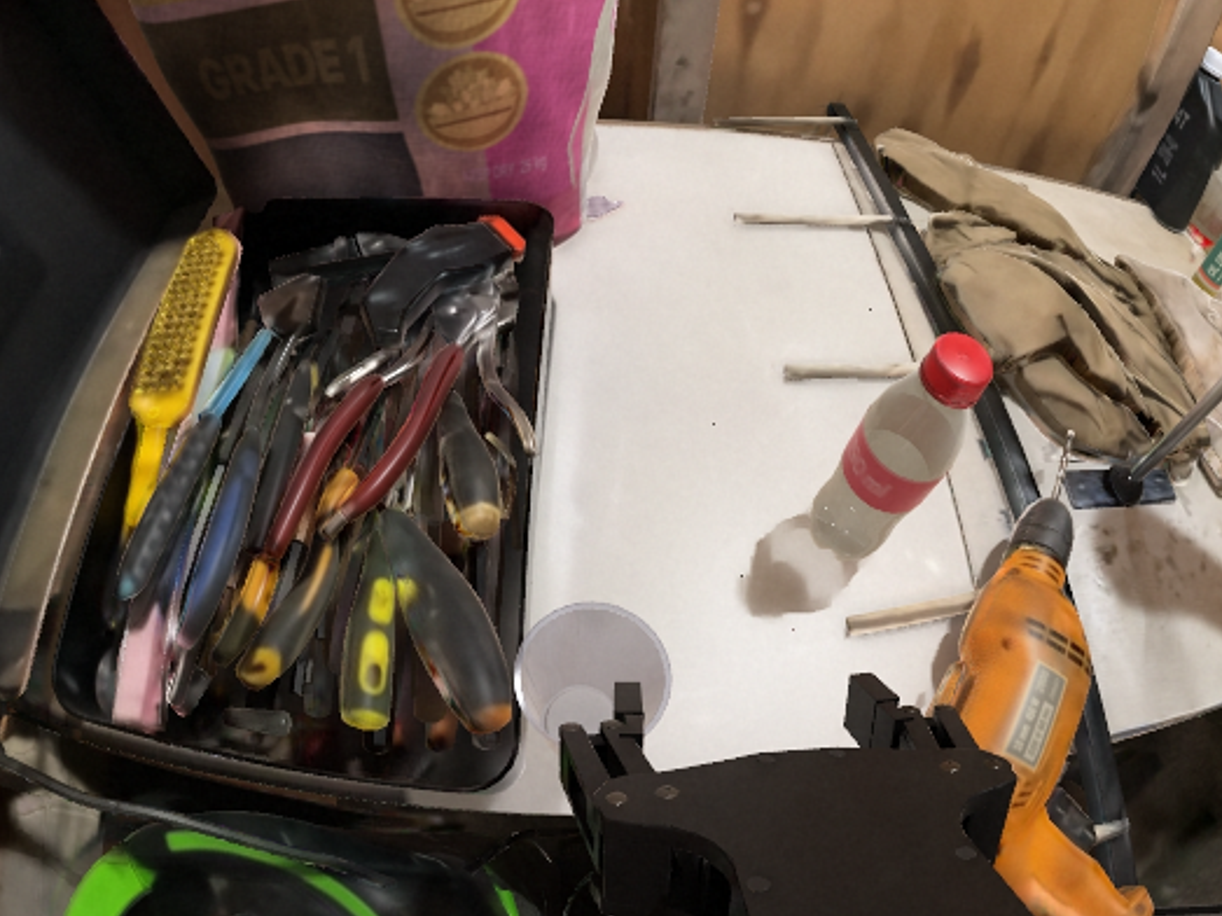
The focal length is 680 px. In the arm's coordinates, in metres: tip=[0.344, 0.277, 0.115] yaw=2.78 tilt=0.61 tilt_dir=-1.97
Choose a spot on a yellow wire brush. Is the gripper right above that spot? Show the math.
Yellow wire brush: at (206, 283)
Where the gripper would land: (671, 765)
Gap right in the picture ≈ -0.292 m
Gap up in the picture ≈ 0.243 m
Picture right, in the arm's axes = (cos(yaw), sin(yaw)) = (cos(2.78), sin(2.78)) = (-0.935, 0.354)
Picture up, in the arm's axes = (-sin(yaw), cos(yaw)) = (-0.354, -0.935)
Move = gap right * picture right + gap up * picture up = -0.292 * (-0.935, 0.354) + 0.243 * (-0.354, -0.935) = (0.187, -0.331) m
Target = tip + move = (0.344, 0.277) + (0.187, -0.331) = (0.531, -0.054) m
Distance to move = sqrt(0.187^2 + (-0.331)^2) = 0.380 m
Lined up (within 0.02 m)? 0.380 >= 0.02, so no
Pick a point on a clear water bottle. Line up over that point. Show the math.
Clear water bottle: at (856, 524)
Where the gripper would land: (671, 765)
Gap right in the picture ≈ 0.098 m
Gap up in the picture ≈ 0.118 m
Picture right, in the arm's axes = (cos(yaw), sin(yaw)) = (cos(2.78), sin(2.78)) = (-0.935, 0.354)
Picture up, in the arm's axes = (-sin(yaw), cos(yaw)) = (-0.354, -0.935)
Move = gap right * picture right + gap up * picture up = 0.098 * (-0.935, 0.354) + 0.118 * (-0.354, -0.935) = (-0.133, -0.076) m
Target = tip + move = (0.344, 0.277) + (-0.133, -0.076) = (0.211, 0.201) m
Distance to move = sqrt((-0.133)^2 + (-0.076)^2) = 0.153 m
Lined up before the move (within 0.02 m)? 0.153 >= 0.02, so no
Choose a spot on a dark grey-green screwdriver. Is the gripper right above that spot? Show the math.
Dark grey-green screwdriver: at (468, 685)
Where the gripper would land: (671, 765)
Gap right in the picture ≈ -0.090 m
Gap up in the picture ≈ 0.016 m
Picture right, in the arm's axes = (cos(yaw), sin(yaw)) = (cos(2.78), sin(2.78)) = (-0.935, 0.354)
Picture up, in the arm's axes = (-sin(yaw), cos(yaw)) = (-0.354, -0.935)
Move = gap right * picture right + gap up * picture up = -0.090 * (-0.935, 0.354) + 0.016 * (-0.354, -0.935) = (0.078, -0.047) m
Target = tip + move = (0.344, 0.277) + (0.078, -0.047) = (0.422, 0.230) m
Distance to move = sqrt(0.078^2 + (-0.047)^2) = 0.091 m
Lined up (within 0.02 m)? 0.091 >= 0.02, so no
